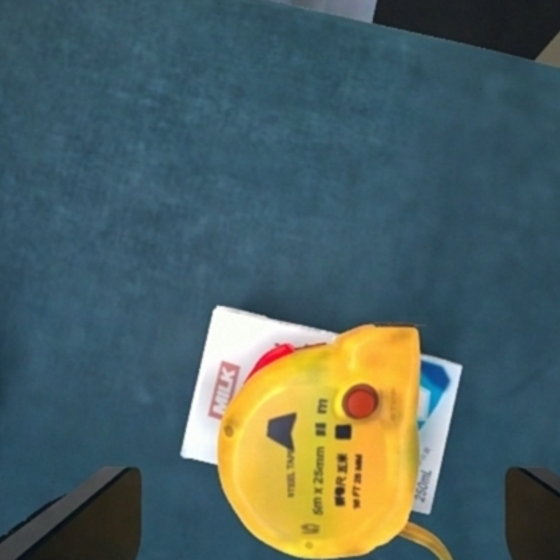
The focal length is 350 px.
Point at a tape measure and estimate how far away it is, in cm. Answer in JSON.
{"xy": [313, 453], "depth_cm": 10.8}
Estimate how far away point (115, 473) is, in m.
0.075
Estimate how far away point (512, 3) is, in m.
0.251
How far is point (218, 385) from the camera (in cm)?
14.6
